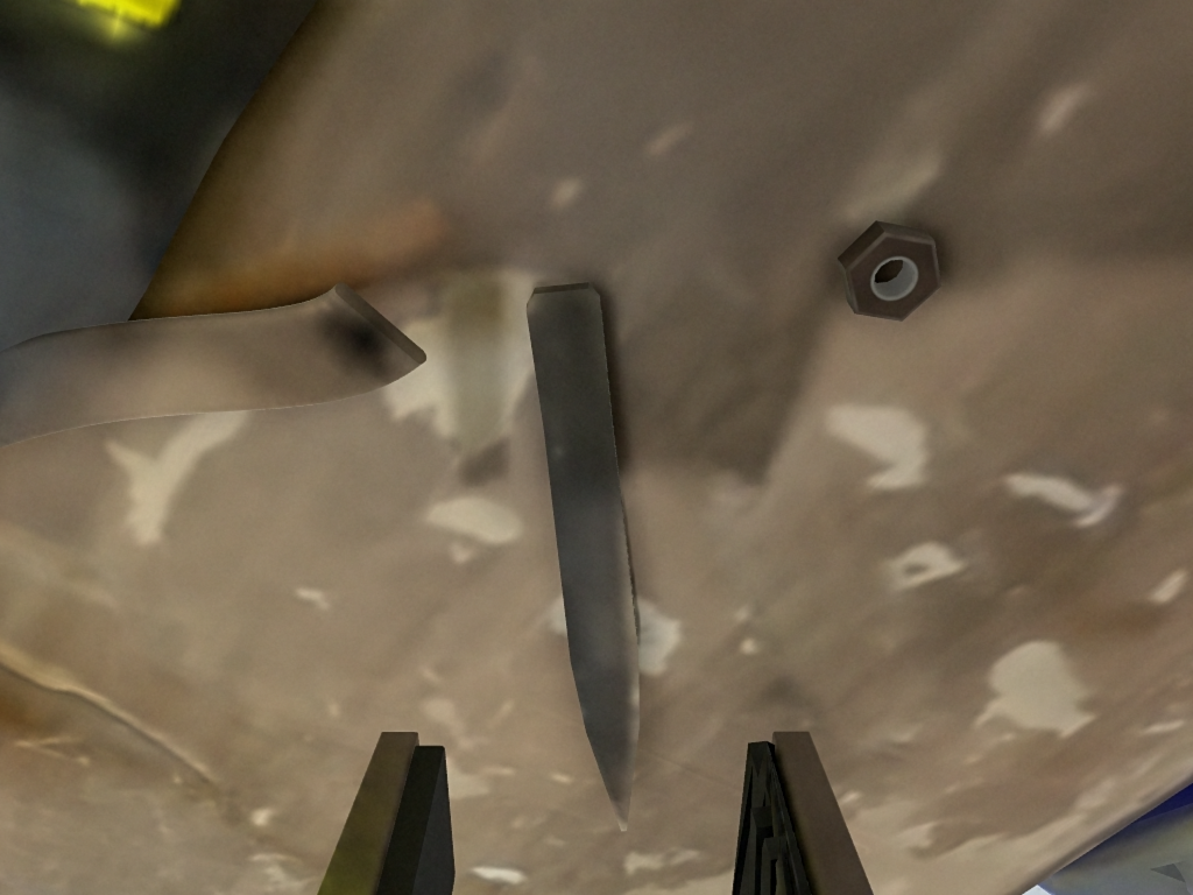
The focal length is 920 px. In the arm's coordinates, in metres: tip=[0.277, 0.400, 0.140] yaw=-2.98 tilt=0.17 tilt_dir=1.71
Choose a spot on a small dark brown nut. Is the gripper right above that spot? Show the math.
Small dark brown nut: at (898, 241)
Going straight down, the gripper lands at: (596, 534)
Gap right in the image ≈ 0.037 m
Gap up in the image ≈ 0.048 m
Image right, in the arm's axes = (cos(yaw), sin(yaw)) = (cos(-2.98), sin(-2.98)) = (-0.987, -0.161)
Image up, in the arm's axes = (-sin(yaw), cos(yaw)) = (0.161, -0.987)
Move = gap right × image right + gap up × image up = 0.037 × (-0.987, -0.161) + 0.048 × (0.161, -0.987) = (-0.029, -0.053) m
Goal = tip + move = (0.277, 0.400) + (-0.029, -0.053) = (0.248, 0.347) m
Distance to move = √((-0.029)² + (-0.053)²) = 0.060 m
Lined up (within 0.02 m)? 0.060 ≥ 0.02, so no
